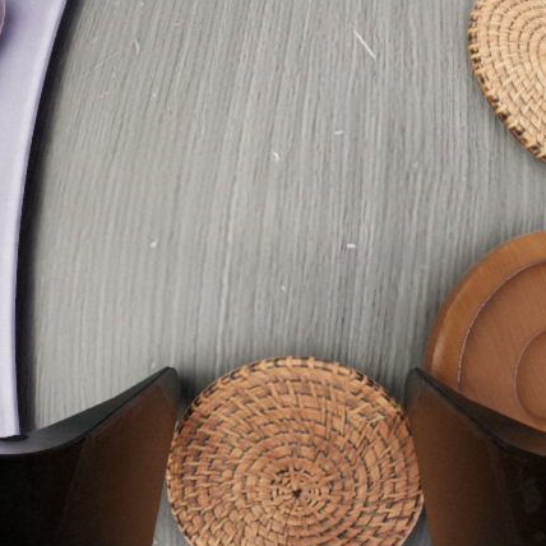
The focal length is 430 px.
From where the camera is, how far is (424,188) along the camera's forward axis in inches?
5.99

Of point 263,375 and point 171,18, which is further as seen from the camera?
point 171,18

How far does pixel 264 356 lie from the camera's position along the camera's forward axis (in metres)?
0.151

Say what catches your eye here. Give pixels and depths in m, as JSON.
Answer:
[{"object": "woven coaster", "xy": [290, 435], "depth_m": 0.141}]

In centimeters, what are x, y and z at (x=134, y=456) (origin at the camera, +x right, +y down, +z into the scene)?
(-3.8, 4.8, 10.5)

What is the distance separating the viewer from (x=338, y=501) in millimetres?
138

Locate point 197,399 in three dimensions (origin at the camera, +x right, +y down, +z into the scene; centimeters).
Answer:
(-2.7, 4.4, 14.5)

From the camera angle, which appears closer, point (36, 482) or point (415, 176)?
point (36, 482)

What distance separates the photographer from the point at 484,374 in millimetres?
138

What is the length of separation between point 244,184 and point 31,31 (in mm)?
137

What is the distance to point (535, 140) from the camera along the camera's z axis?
0.472 ft

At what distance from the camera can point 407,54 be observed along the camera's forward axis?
0.157m

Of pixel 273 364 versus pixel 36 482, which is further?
pixel 273 364

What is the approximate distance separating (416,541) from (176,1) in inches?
9.77

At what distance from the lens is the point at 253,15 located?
16.2 centimetres

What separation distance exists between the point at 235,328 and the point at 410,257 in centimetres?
6.7

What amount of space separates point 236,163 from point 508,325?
115mm

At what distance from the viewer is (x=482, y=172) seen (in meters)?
0.151
